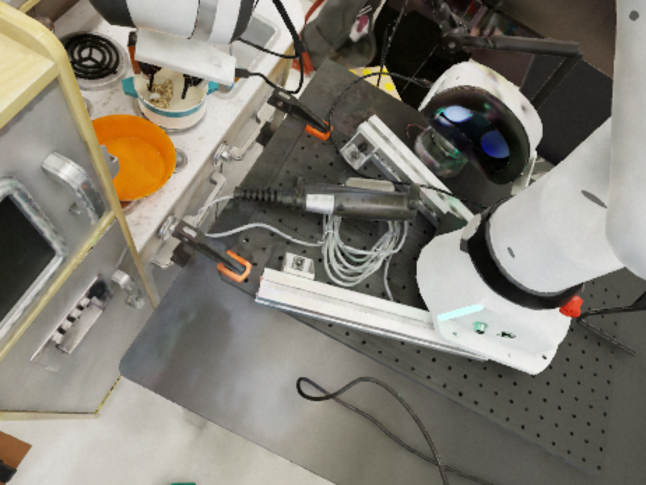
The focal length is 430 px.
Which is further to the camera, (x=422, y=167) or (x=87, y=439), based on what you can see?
(x=87, y=439)

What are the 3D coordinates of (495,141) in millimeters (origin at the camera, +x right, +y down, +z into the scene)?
(261, -152, 655)

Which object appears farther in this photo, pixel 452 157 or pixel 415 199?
pixel 452 157

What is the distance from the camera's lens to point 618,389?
67.5 cm

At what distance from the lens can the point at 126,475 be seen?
1074mm

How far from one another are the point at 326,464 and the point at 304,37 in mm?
1408

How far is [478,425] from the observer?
1.942ft

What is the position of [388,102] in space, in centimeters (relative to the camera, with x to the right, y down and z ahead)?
(11.4, -24.5, 76.1)

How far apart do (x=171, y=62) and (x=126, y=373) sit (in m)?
0.407

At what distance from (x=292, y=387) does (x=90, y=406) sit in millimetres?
676

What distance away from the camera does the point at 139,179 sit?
74.3 cm

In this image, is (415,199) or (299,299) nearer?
(299,299)

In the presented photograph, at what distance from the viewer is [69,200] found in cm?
44.1

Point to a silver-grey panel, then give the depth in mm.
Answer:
[60, 336], 572 mm

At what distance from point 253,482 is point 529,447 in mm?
794

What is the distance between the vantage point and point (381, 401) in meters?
0.567

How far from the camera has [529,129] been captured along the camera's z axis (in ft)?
2.014

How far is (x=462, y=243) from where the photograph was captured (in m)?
0.509
